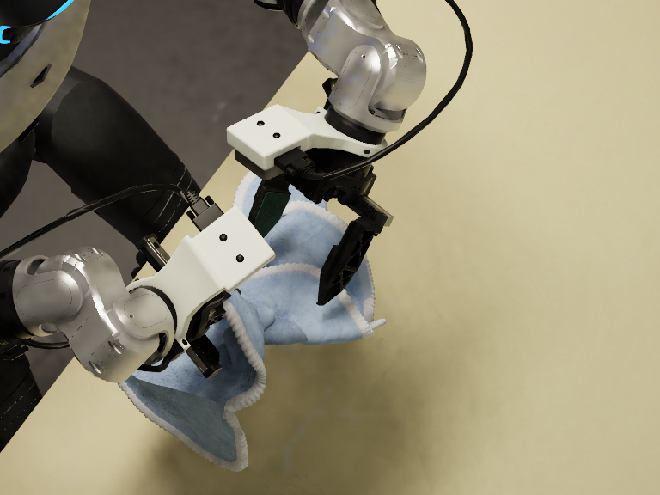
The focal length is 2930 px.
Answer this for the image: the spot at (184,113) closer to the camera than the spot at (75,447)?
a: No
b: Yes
a
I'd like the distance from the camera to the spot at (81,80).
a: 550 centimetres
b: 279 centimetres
b
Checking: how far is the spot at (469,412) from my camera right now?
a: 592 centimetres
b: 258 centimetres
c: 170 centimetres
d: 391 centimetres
b
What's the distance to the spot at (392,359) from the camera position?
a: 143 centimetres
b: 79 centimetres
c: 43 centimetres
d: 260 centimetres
d
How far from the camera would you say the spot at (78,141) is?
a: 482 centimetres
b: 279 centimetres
b
